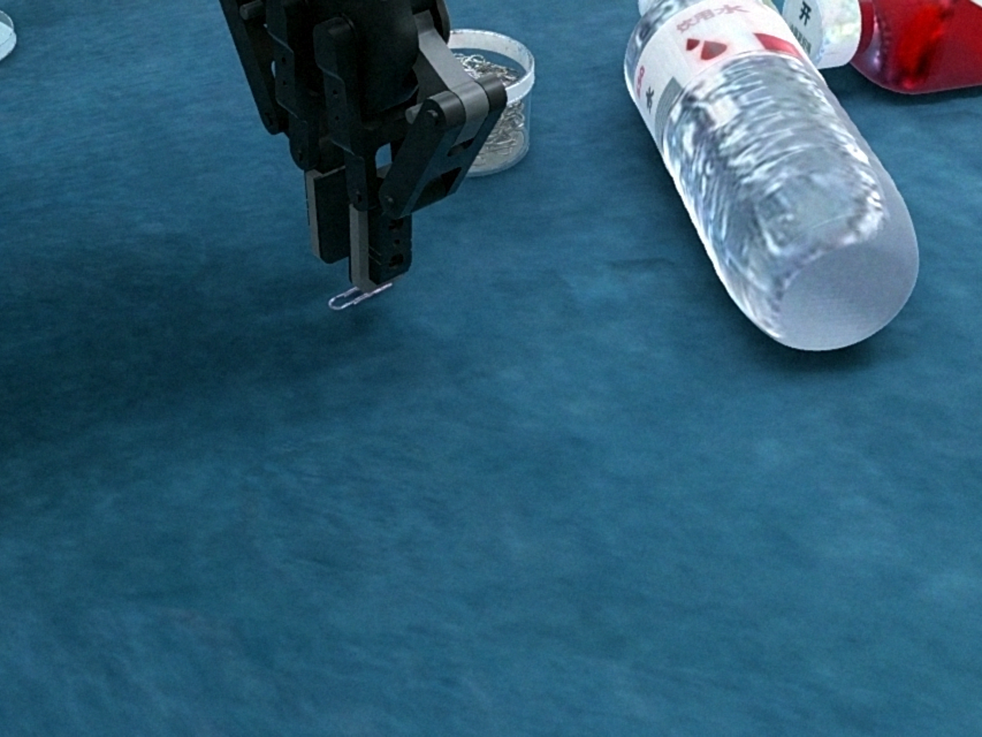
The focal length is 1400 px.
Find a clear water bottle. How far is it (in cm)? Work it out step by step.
Position in the image: (819, 274)
Edges: (686, 206), (853, 123)
Apparent size = √((853 - 686)² + (206 - 123)²) = 186 px
Actual size ≈ 6.6 cm
Distance from the camera = focal length · actual size / apparent size = 1400 · 6.6 / 186 = 49.7 cm
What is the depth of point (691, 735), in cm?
38.3
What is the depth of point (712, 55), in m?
0.543
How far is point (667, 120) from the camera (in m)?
0.552
